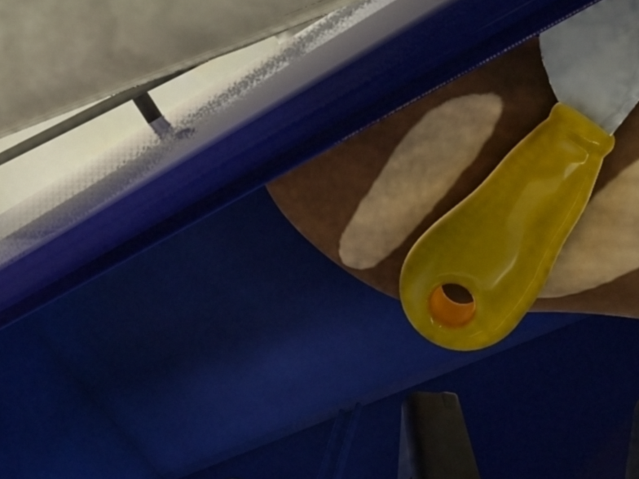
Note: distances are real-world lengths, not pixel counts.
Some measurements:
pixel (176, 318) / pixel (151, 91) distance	34.2 in
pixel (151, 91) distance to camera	47.1 in
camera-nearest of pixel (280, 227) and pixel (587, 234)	pixel (587, 234)
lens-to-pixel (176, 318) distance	13.8 in
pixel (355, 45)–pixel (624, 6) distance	3.4 in
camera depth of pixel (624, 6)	8.9 in
